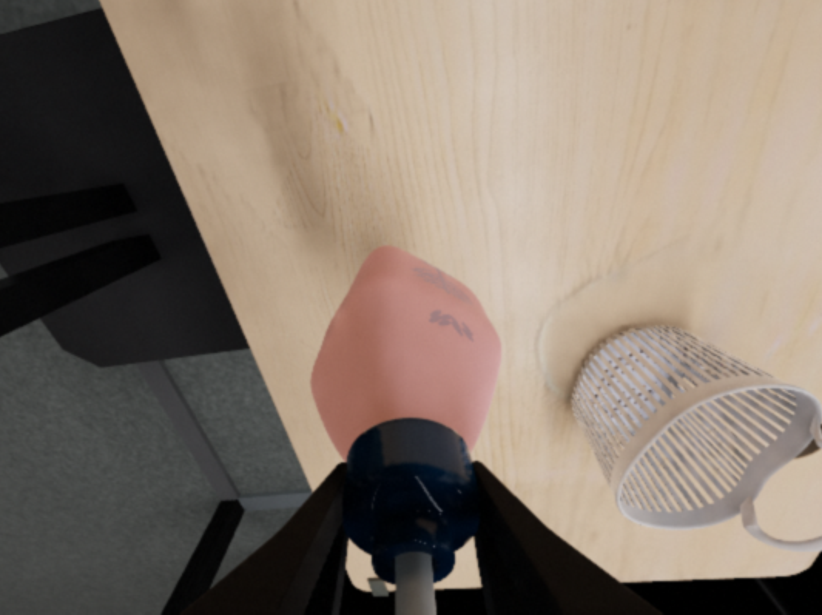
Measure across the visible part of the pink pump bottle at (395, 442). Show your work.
Actual size ≈ 11.2 cm
Endpoints: (378, 576), (420, 259)
Apparent size = sqrt((420 - 378)^2 + (576 - 259)^2) = 320 px
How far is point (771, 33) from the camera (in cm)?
19.6
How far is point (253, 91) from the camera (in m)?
0.22
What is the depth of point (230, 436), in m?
1.23
